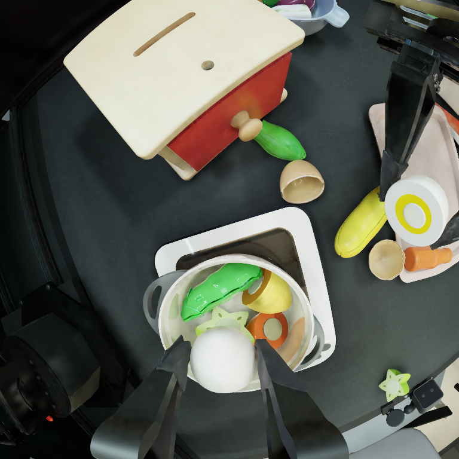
gripper-closest of the wooden box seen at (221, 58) and the yellow banana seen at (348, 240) = The yellow banana
